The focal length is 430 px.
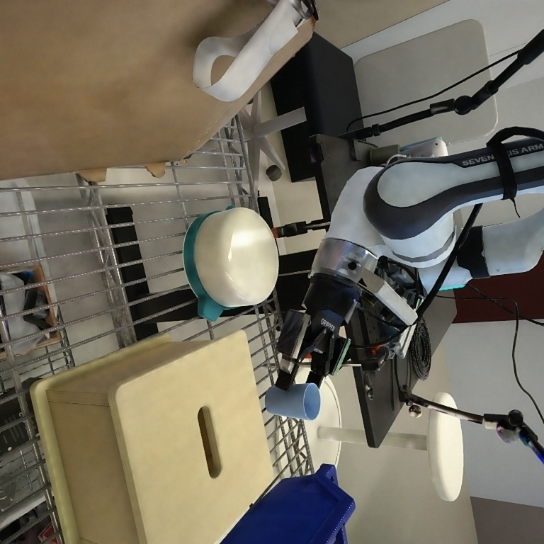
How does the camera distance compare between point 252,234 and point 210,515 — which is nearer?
point 210,515

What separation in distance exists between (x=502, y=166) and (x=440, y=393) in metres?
1.451

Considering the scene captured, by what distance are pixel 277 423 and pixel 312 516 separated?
4.516 feet

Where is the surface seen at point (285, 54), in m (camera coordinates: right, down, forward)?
(0.014, -0.223, 0.439)

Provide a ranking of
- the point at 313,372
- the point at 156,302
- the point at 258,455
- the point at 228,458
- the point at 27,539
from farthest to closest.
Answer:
the point at 156,302, the point at 27,539, the point at 313,372, the point at 258,455, the point at 228,458

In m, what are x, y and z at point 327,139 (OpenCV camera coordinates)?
(0.105, -0.250, 0.807)

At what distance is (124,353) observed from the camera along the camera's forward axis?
408 millimetres

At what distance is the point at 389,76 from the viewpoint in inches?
65.45

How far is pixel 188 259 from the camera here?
494 millimetres

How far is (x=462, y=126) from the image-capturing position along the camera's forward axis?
158.2 cm

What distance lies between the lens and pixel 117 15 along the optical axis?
0.273 meters

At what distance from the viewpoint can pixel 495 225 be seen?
3.060 ft

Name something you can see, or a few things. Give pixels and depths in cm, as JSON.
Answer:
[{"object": "light blue cup", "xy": [306, 398], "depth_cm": 61.1}, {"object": "white strap", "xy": [261, 46], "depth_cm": 33.4}, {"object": "round stool", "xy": [439, 439], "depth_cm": 155.2}, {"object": "wooden box", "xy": [143, 435], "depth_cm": 29.5}]

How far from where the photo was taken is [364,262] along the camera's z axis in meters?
0.601

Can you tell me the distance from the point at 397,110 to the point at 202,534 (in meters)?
1.664

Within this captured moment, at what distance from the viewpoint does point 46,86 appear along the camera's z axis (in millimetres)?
285

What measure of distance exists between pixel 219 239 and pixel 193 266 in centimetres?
4.6

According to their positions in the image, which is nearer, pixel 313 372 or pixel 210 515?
pixel 210 515
